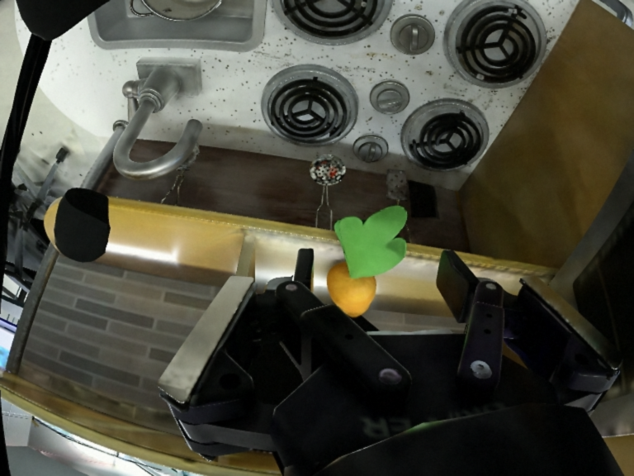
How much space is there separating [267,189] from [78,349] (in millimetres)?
330

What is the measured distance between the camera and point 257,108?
43.1 centimetres

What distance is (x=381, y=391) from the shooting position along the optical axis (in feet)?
0.229

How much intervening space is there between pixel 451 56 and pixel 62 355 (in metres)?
0.566

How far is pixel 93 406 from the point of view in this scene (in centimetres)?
25.2

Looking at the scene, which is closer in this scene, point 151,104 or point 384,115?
point 151,104

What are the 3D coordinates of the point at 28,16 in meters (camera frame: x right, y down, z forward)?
(-0.049, -0.037, 0.030)

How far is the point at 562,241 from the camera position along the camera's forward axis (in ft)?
0.902

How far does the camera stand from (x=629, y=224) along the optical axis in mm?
138

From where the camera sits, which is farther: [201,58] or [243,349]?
[201,58]

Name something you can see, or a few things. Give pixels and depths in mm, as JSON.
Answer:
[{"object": "desk chair", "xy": [21, 235], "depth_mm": 1012}, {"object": "utensil", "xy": [328, 159], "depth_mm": 426}, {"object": "hob knob", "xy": [415, 40], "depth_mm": 306}, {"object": "carrot plush toy", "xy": [367, 247], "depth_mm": 226}, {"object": "tap spout", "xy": [127, 142], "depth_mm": 301}]

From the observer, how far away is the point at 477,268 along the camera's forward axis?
26.9cm

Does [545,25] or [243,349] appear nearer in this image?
[243,349]

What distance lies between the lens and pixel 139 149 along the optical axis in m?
0.472

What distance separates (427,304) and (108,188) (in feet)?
1.549

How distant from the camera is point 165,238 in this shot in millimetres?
270

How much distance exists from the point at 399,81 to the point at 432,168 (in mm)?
161

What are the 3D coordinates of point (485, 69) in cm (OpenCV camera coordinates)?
(20.4, -20.3, 32.1)
